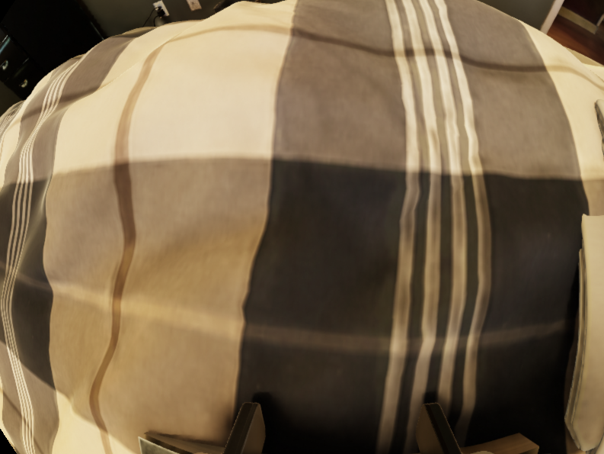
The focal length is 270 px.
If I'm looking through this camera, how far away is the point at <460, 330>?
A. 9.0 centimeters
B. 14.9 centimeters
=> A
Depth-wise, the point at <380, 18> or the folded sheet at <600, 336>: which comes first?
A. the point at <380, 18>
B. the folded sheet at <600, 336>
=> B
Can you tell how far the point at <442, 227> is from the camera?
A. 6.3 centimeters
B. 10.4 centimeters
=> B
distance the point at <327, 387> and the folded sheet at <600, 336>
A. 5.8 centimeters
B. 12.5 centimeters
=> B
